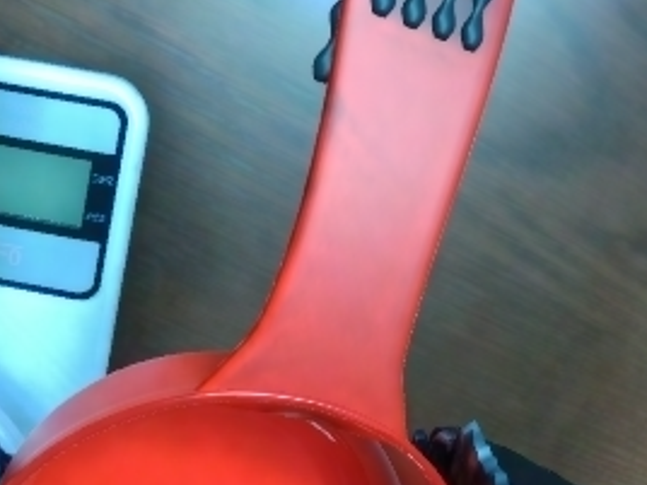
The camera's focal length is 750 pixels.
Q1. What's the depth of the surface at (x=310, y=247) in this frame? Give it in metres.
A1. Its depth is about 0.08 m.

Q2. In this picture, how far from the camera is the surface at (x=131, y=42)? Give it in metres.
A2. Looks like 0.21 m.

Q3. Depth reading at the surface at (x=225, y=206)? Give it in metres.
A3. Its depth is about 0.22 m.

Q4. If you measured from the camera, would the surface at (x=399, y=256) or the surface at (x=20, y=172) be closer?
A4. It's the surface at (x=399, y=256).

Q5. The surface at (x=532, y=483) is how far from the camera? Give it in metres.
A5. 0.09 m from the camera.

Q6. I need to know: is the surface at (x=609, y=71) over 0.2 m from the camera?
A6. Yes

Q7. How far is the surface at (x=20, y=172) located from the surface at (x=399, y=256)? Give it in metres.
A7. They're about 0.14 m apart.

